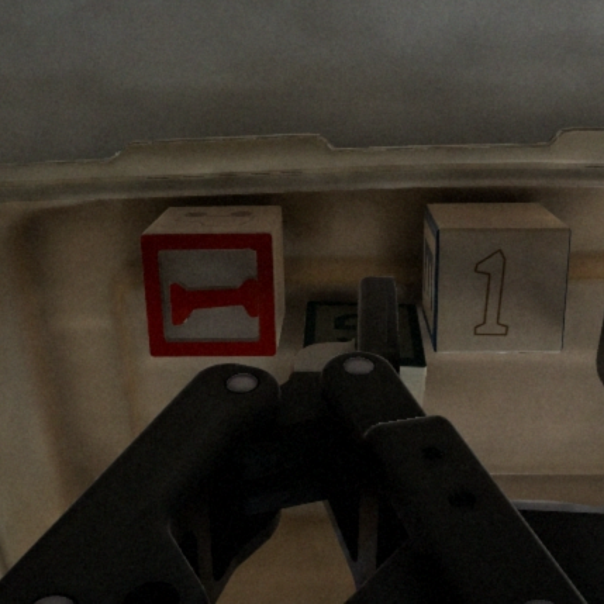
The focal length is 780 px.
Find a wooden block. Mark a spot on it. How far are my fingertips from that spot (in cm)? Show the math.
Where the fingertips would meet: at (492, 316), depth ≈ 17.2 cm
Wooden block: at (476, 280), depth ≈ 17.7 cm
Ahead = object depth − fingertip depth = 17.7 − 17.2 = 0.5 cm
Right of the fingertips ≈ -0.2 cm
Down from the fingertips ≈ -0.8 cm
Straight-line distance = √(ahead² + right² + down²) = √(0.5² + (-0.2)² + (-0.8)²) = 1.0 cm
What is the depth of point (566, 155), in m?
0.152
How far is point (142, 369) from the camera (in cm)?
22.3
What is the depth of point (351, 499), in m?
0.129
